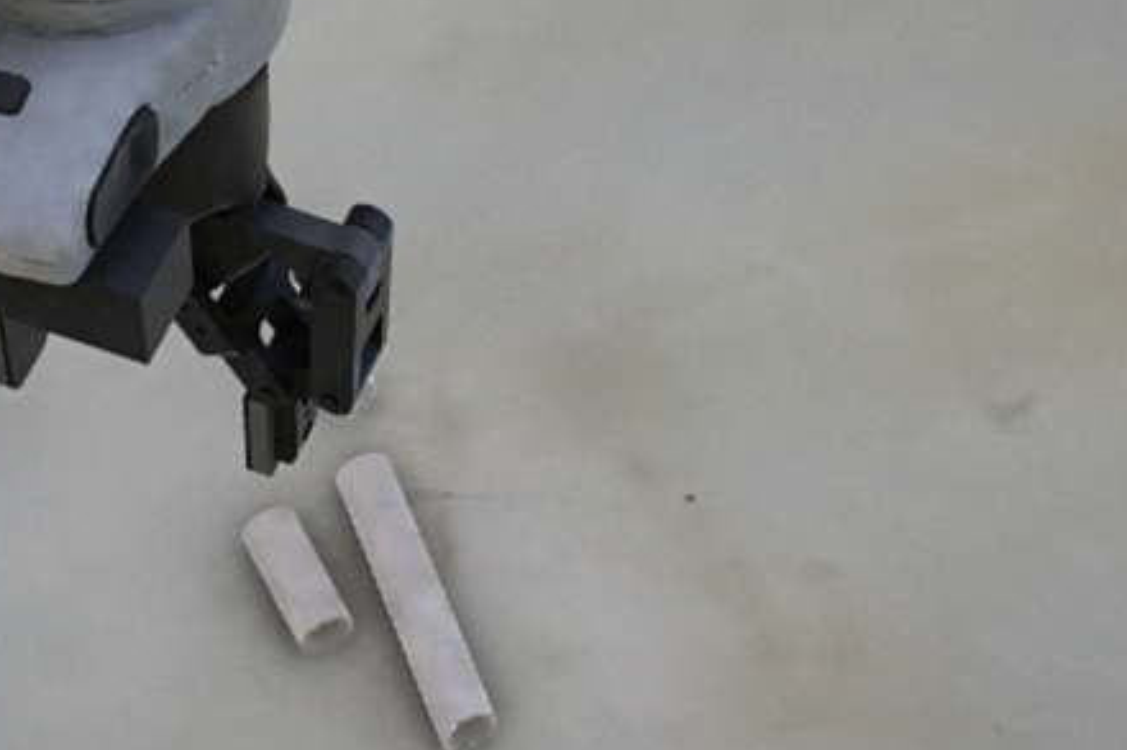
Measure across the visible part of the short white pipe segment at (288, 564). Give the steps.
Physical span ≈ 5.2 cm
Opposite edges: (260, 512), (333, 647)
Span in pixels = sqrt((333 - 260)^2 + (647 - 512)^2) = 153 px
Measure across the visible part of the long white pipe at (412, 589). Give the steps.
Physical span ≈ 10.9 cm
Opposite edges: (358, 455), (474, 744)
Span in pixels = sqrt((474 - 358)^2 + (744 - 455)^2) = 311 px
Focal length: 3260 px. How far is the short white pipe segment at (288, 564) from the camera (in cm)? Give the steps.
Distance = focal length * physical span / span in pixels = 3260 * 5.2 / 153 = 110.8 cm
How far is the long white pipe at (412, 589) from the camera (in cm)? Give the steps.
Distance = focal length * physical span / span in pixels = 3260 * 10.9 / 311 = 114.3 cm
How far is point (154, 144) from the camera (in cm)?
72.3
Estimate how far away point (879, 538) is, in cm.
111.3
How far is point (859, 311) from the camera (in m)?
1.170
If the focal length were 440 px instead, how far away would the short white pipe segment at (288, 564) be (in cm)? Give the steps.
Distance = focal length * physical span / span in pixels = 440 * 5.2 / 153 = 15.0 cm
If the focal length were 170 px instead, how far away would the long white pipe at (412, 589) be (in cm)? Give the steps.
Distance = focal length * physical span / span in pixels = 170 * 10.9 / 311 = 6.0 cm
